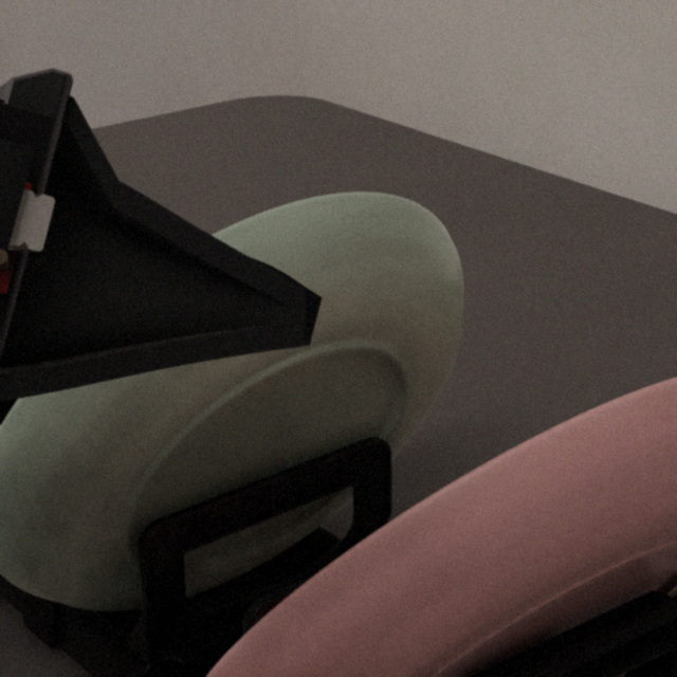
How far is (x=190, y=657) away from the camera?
2.116 feet

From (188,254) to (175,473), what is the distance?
0.237 m

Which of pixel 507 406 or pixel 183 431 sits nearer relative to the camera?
pixel 183 431

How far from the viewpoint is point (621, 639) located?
0.508 meters

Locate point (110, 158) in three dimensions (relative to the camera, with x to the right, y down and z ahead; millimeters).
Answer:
(-165, -131, 1279)

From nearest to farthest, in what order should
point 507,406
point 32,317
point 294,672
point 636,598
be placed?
point 32,317 → point 294,672 → point 636,598 → point 507,406

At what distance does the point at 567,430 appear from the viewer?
1.426ft

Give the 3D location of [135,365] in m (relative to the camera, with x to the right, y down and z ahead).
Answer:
(-0.040, 0.005, 0.345)

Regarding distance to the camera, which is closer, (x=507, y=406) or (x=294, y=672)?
(x=294, y=672)

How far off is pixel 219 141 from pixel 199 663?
71.7cm

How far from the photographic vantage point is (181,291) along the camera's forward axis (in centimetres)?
35.7

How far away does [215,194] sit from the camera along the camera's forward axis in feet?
3.890

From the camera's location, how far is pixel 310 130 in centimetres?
132.1

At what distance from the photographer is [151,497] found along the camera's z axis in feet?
1.918

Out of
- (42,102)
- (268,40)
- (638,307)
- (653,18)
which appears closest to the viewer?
(42,102)

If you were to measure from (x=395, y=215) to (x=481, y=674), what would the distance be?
0.524 feet

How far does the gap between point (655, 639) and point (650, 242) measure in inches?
21.71

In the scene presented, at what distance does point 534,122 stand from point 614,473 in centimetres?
78.3

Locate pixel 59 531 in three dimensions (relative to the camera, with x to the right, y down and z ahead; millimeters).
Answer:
(-90, 62, 570)

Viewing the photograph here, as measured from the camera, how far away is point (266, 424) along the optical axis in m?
0.594

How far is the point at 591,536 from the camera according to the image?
442 millimetres

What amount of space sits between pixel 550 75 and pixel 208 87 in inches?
18.42
